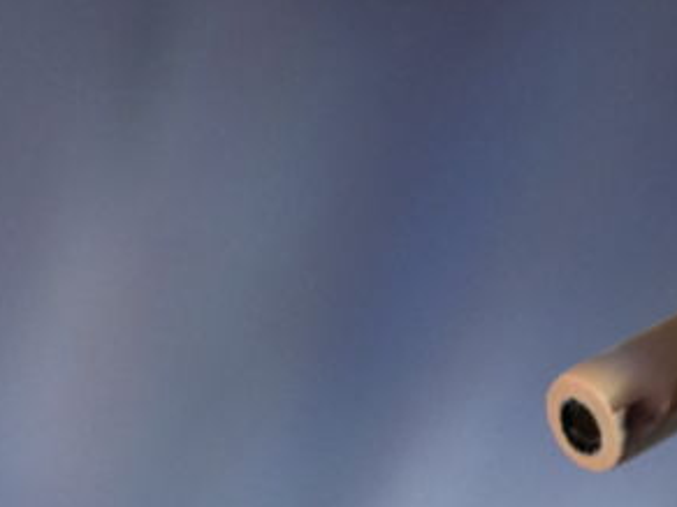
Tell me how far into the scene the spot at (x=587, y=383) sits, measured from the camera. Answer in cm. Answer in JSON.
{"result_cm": 118.5}

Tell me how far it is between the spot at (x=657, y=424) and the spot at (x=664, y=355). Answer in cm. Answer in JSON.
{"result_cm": 2.1}

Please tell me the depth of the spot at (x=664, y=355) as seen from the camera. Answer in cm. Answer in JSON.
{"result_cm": 119.7}

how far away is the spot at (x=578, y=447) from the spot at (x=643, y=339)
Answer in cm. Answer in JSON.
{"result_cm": 3.7}

